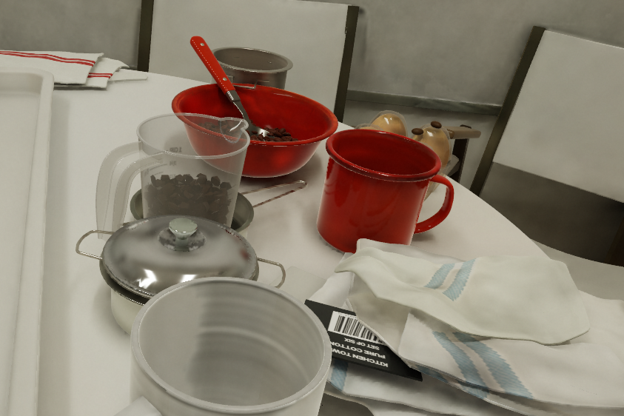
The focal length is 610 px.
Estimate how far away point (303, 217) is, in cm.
53.5
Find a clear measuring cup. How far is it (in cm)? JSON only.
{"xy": [192, 172], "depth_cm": 41.9}
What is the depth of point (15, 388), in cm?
29.4
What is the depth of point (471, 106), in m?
1.418
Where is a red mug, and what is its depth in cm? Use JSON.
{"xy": [357, 172], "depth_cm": 44.7}
